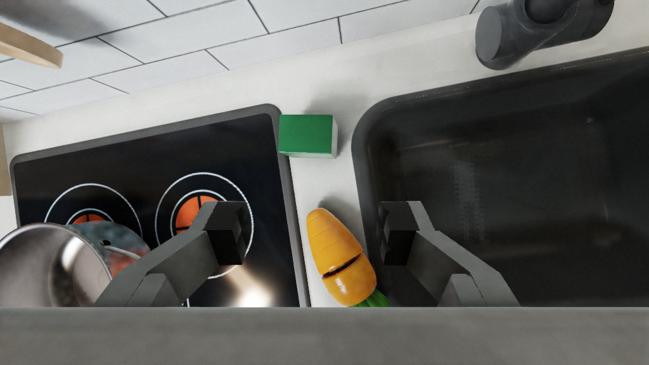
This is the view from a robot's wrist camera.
Range to the spot at pixel (473, 73)?
Answer:
approx. 199 mm
Range to the green block seen at (309, 136)?
Answer:
approx. 178 mm
Range to the carrot seen at (329, 253)?
Answer:
approx. 180 mm
Range to the spot at pixel (40, 184)?
Answer:
approx. 249 mm
Range to the spot at pixel (588, 151)?
Answer:
approx. 241 mm
Range to the spot at pixel (482, 280)?
Answer:
approx. 68 mm
